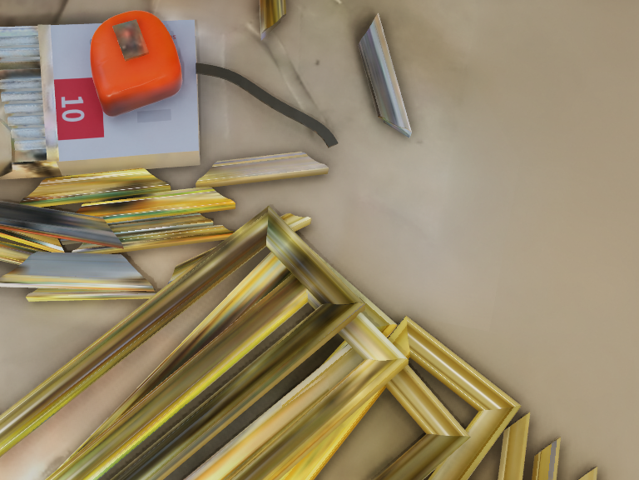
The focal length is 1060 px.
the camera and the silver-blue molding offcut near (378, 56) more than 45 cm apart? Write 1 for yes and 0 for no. 1
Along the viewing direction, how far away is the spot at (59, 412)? 81 cm
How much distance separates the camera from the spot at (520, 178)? 90 cm
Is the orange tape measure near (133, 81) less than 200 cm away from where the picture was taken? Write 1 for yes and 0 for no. 1
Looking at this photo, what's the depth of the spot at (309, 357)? 84 cm
